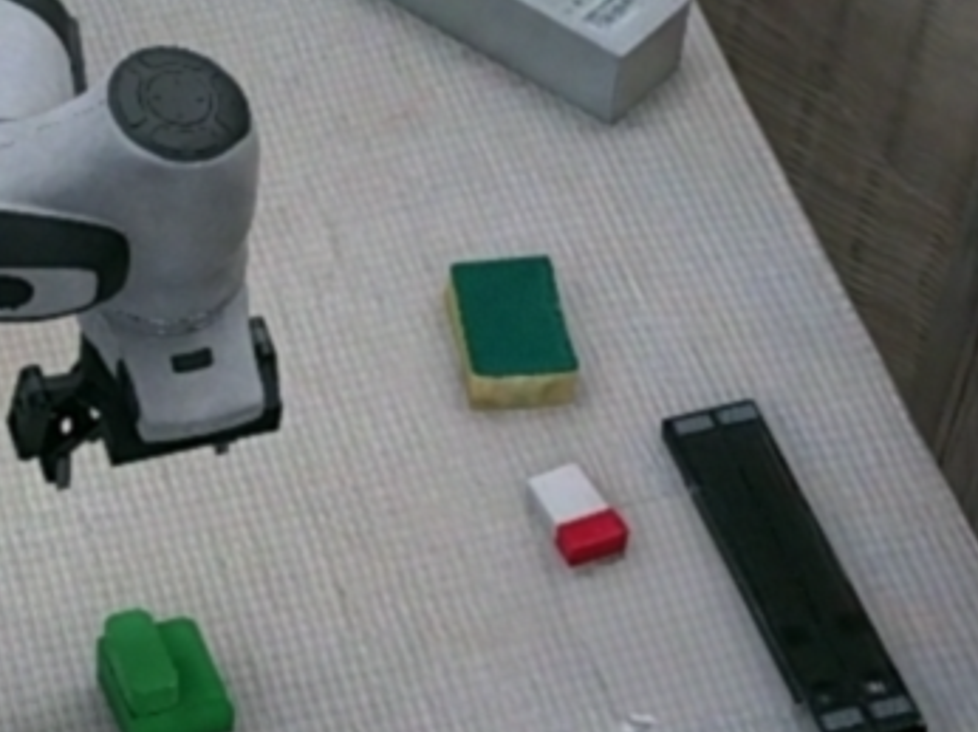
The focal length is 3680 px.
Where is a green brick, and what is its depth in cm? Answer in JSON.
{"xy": [139, 659], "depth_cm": 208.7}
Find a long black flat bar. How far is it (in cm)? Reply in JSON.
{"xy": [801, 617], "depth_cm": 214.9}
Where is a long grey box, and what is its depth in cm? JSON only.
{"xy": [575, 49], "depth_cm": 242.9}
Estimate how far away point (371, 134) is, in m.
2.450
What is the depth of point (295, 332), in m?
2.332
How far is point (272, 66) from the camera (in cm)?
249.5
